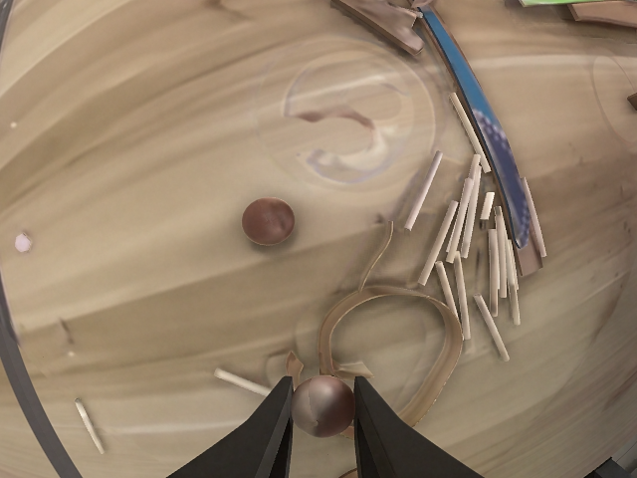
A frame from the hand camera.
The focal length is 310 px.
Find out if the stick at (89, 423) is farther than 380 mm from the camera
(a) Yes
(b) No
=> (b)
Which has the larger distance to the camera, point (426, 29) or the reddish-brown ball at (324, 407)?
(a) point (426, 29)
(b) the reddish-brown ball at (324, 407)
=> (a)
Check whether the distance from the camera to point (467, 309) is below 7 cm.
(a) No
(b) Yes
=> (a)
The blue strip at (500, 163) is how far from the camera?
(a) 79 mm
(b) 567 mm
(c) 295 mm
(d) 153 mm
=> (d)
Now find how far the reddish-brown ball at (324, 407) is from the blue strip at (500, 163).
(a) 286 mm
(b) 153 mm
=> (b)
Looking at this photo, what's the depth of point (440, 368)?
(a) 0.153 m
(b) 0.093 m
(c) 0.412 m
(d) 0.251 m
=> (a)
